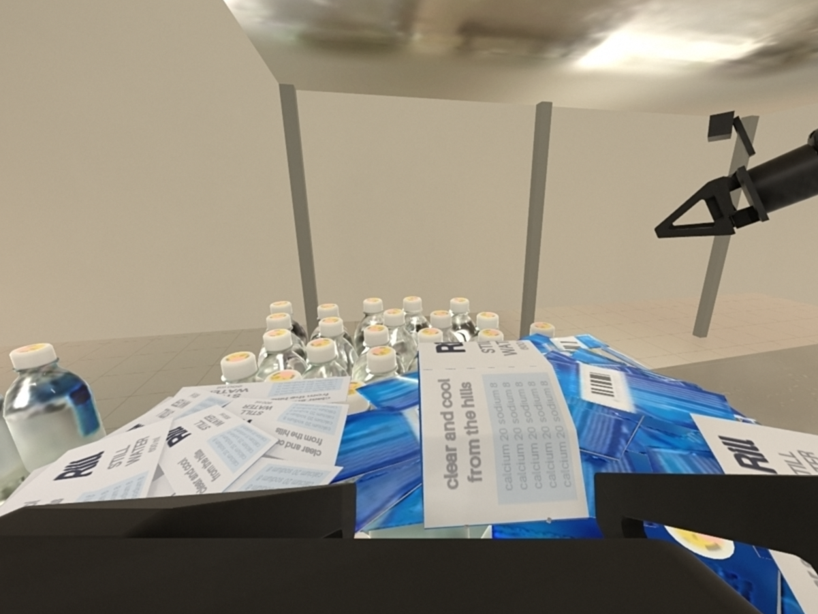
For the arm to point straight at the blue label at <621, 394>, its up/down shift in the gripper's own frame is 13 mm up.
To line up with point <247, 432>, the gripper must shift left.
The lateral correction needed for the blue label at <621, 394> is to the right.
In the comparison of point <394, 514> and point <417, 431>, the gripper's nearest is point <394, 514>.
The forward distance from the fingertips along the gripper's axis to the blue label at <621, 394> is 105 mm.
